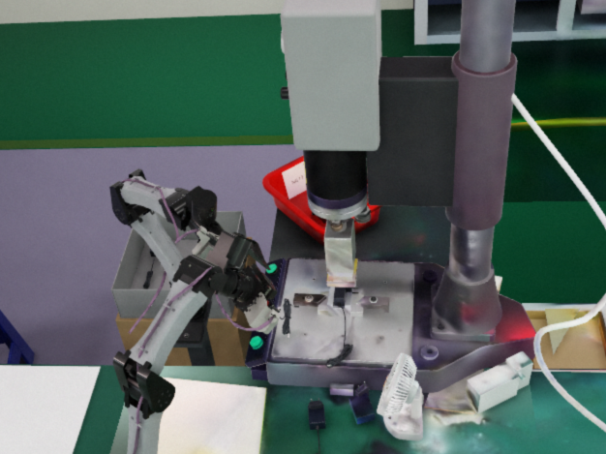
Distance of the white oblong box at pixel 500,389 from the lens?
A: 1.10m B: 0.62m C: 1.98m D: 0.34m
-> C: 1.98m
At what distance from the camera does the surface at 303,21 appear?
A: 1.02m B: 1.56m C: 0.67m D: 0.44m
-> B: 1.56m
Check: the small white fan at pixel 402,414 nearer than 1.5m to camera?
A: No B: Yes
-> A: No
